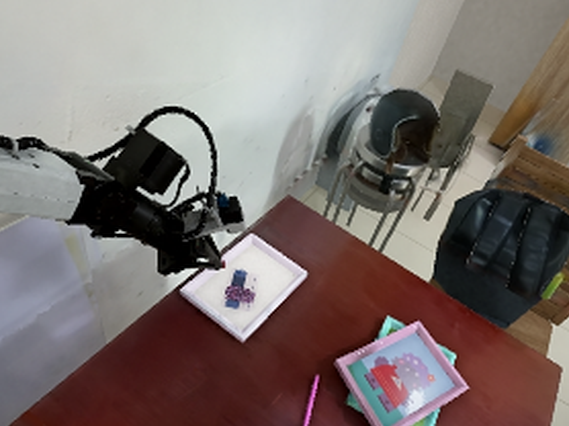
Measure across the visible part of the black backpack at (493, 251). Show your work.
Physical size ≈ 34.3 cm
Endpoints: (444, 229), (560, 281)
Size in pixels = √((560 − 444)² + (281 − 229)²) = 127 px
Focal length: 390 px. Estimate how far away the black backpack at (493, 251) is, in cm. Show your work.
Distance from the camera = focal length × physical size / size in pixels = 390 × 34.3 / 127 = 105.3 cm
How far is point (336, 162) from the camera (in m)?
1.938
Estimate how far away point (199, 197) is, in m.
0.521
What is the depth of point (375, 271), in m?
0.792
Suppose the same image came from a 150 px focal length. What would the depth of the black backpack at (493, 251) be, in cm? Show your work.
Distance from the camera = focal length × physical size / size in pixels = 150 × 34.3 / 127 = 40.5 cm
